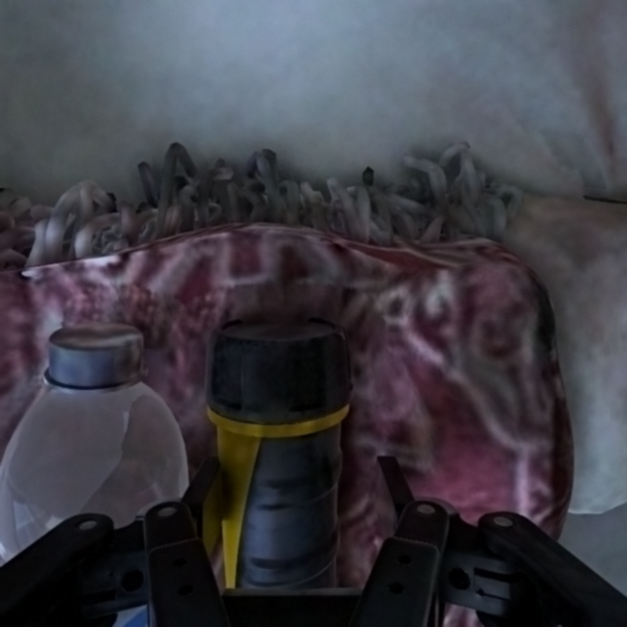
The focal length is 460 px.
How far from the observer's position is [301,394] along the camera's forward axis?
0.455ft

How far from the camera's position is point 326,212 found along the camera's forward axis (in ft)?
0.669

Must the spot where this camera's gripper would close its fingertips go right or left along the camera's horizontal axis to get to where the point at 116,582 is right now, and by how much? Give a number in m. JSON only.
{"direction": "left", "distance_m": 0.045}

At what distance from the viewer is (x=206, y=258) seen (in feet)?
0.545

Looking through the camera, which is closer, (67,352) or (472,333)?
(67,352)

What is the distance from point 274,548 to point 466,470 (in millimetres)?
72

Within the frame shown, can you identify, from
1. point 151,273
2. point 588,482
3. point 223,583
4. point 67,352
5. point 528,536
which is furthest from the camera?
point 588,482

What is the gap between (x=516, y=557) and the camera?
0.104 metres

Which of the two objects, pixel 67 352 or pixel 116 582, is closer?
pixel 116 582

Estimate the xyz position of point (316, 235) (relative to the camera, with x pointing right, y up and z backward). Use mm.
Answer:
(1, 29, -169)

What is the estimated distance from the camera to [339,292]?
173 mm

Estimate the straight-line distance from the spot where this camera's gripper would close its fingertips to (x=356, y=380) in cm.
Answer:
4.2

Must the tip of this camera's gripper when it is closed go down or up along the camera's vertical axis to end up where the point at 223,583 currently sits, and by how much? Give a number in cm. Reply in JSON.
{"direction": "down", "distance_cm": 5.0}

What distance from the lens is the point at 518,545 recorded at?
105mm

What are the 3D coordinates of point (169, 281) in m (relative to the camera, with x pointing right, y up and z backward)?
(-0.051, 0.011, -0.163)

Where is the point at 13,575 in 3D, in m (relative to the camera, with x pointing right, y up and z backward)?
(-0.063, -0.055, -0.096)

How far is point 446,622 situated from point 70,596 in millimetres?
144

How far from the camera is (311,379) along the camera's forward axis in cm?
14.0

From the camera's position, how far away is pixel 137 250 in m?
0.164

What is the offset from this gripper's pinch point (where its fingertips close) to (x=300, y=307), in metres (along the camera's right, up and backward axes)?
(0.000, 0.065, -0.003)

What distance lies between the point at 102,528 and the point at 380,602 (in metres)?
0.072

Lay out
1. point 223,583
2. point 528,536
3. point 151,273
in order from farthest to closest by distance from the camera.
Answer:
point 223,583 > point 151,273 > point 528,536

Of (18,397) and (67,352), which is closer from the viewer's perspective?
(67,352)

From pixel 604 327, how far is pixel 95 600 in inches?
8.31

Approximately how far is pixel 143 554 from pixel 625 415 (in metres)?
0.210

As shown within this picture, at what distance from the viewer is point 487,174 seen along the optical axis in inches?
8.49
